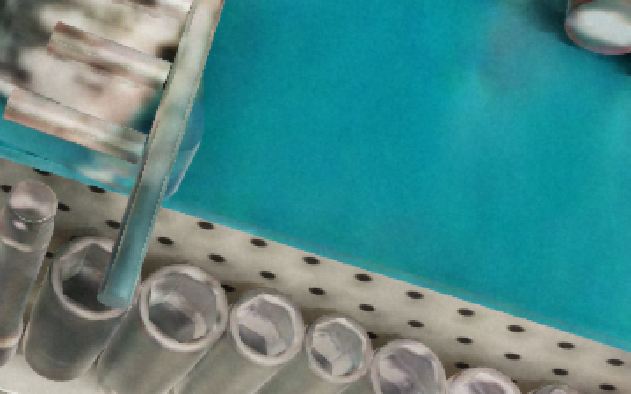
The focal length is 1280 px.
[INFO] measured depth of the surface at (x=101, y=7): 14 centimeters
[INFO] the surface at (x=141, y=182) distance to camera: 13 centimeters
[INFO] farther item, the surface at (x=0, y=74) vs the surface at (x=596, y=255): the surface at (x=596, y=255)
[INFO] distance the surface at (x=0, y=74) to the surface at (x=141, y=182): 2 centimeters
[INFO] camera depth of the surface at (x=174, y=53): 14 centimeters
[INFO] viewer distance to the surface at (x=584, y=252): 17 centimeters
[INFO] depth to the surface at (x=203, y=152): 16 centimeters
